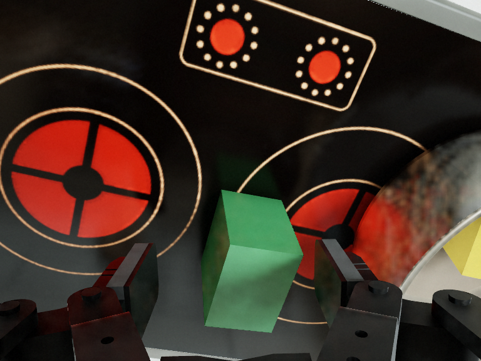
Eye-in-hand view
Along the approach axis only, how far from the fingertips to the spot at (366, 256)? [centimetres] Leave out the unit.
=> 1.4
how much distance between gripper fingers and the spot at (392, 143)
[centimetres] Leave out the unit.
=> 8.1
How far does the camera sit from the spot at (473, 123)? [centimetres] Leave out the unit.
=> 16.9
